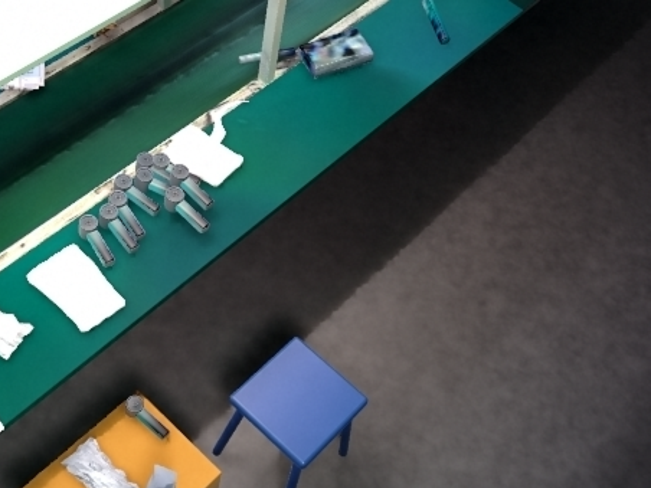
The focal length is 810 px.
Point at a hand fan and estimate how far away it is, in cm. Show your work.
Pixel: (111, 216)
Opposite edges: (102, 206), (129, 253)
Apparent span = sqrt((129 - 102)**2 + (253 - 206)**2) = 54 px
Actual span ~ 14.7 cm
Depth = focal length * actual span / apparent span = 810 * 14.7 / 54 = 220.5 cm
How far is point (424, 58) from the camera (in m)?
2.669
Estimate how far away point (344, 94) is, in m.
2.544
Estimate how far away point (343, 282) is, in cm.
306.5
